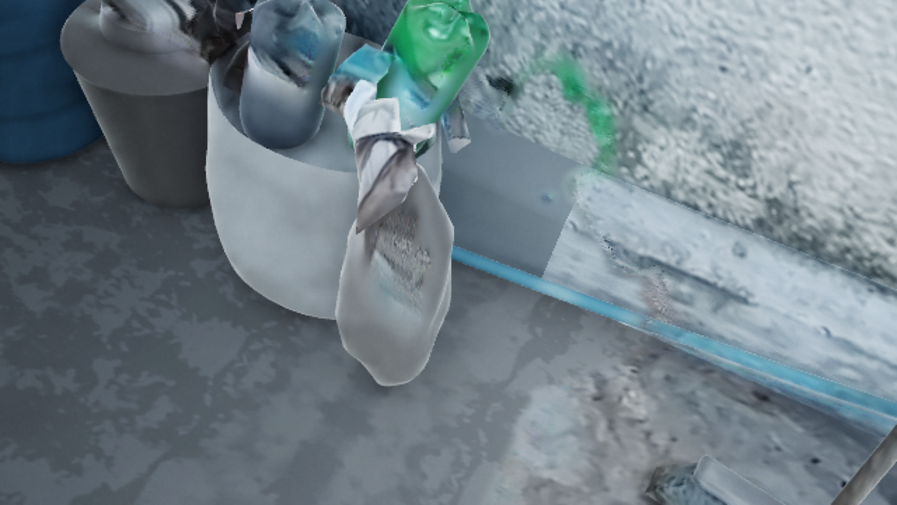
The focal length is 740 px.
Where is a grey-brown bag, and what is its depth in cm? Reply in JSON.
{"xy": [407, 213], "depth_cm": 64.8}
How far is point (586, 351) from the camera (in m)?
0.99
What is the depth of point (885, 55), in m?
0.72
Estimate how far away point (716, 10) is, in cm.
76.9
